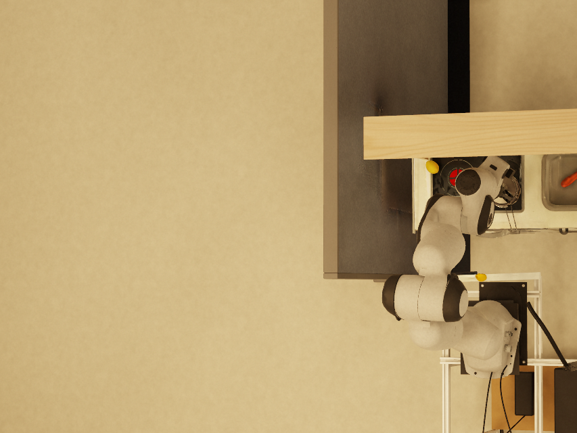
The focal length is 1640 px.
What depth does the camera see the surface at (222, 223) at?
19 ft.

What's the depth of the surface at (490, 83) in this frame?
18 ft.

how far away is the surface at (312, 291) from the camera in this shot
19 ft.

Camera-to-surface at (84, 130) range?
20 ft.

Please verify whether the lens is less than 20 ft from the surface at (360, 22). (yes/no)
Yes.

